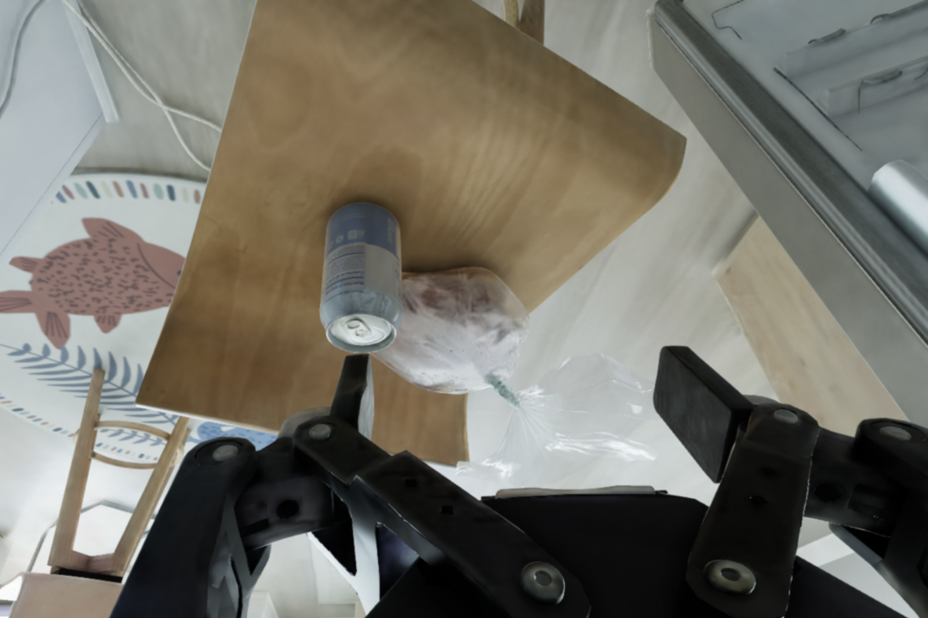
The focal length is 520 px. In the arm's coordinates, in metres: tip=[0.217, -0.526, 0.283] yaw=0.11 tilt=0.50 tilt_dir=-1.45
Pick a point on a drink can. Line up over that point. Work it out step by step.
Drink can: pixel (362, 292)
Where the gripper would land: (448, 18)
Gap right in the picture: about -0.070 m
Gap up in the picture: about -0.147 m
Picture right, in the arm's axes = (cos(yaw), sin(yaw)) = (cos(0.11), sin(0.11)) = (0.994, 0.110)
Picture up, in the arm's axes = (-sin(yaw), cos(yaw)) = (-0.110, 0.994)
Move = gap right * picture right + gap up * picture up = -0.070 * (0.994, 0.110) + (-0.147) * (-0.110, 0.994) = (-0.053, -0.154) m
Goal = tip + move = (0.217, -0.526) + (-0.053, -0.154) = (0.164, -0.680) m
Distance to move = sqrt((-0.053)^2 + (-0.154)^2) = 0.163 m
Lined up before the move (within 0.02 m)? 0.163 >= 0.02, so no
